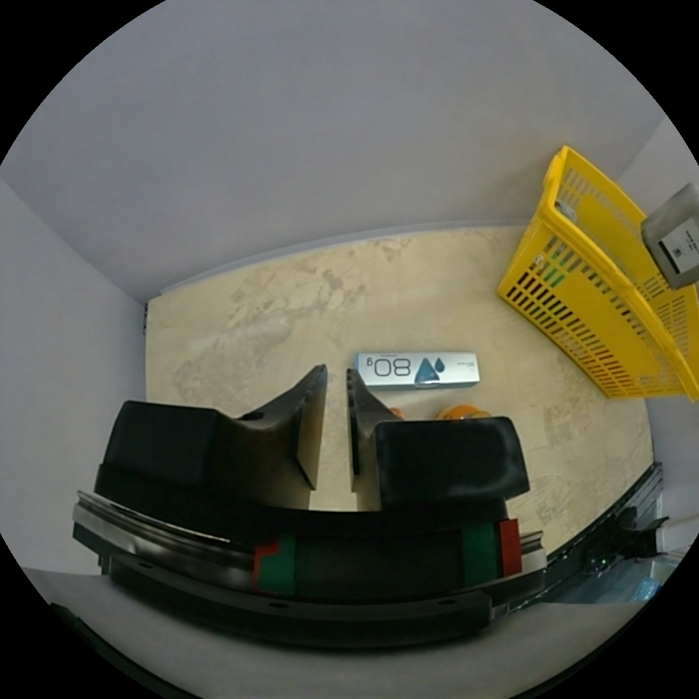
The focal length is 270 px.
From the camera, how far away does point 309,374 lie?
0.409 feet

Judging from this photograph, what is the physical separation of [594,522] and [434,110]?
2.744 ft

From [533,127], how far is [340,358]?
0.55m

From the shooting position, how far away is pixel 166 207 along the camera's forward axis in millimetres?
305

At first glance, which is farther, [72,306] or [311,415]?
[72,306]

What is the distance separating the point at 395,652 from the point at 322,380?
0.12 m

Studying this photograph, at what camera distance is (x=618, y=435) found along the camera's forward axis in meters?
0.38

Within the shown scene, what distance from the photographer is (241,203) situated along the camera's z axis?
357 millimetres

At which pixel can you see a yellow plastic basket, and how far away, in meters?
(627, 248), 0.343 meters

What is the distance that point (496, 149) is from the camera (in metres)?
0.34

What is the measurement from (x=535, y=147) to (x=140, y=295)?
2.825 ft

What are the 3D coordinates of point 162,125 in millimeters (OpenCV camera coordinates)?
(-221, -266, 188)

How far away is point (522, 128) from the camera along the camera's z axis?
290 mm

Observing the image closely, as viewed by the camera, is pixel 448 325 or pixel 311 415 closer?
pixel 311 415

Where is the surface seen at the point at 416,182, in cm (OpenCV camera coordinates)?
(11.6, -29.2, 40.5)

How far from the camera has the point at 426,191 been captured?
430 millimetres

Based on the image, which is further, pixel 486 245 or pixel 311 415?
pixel 486 245

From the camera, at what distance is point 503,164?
0.37 meters
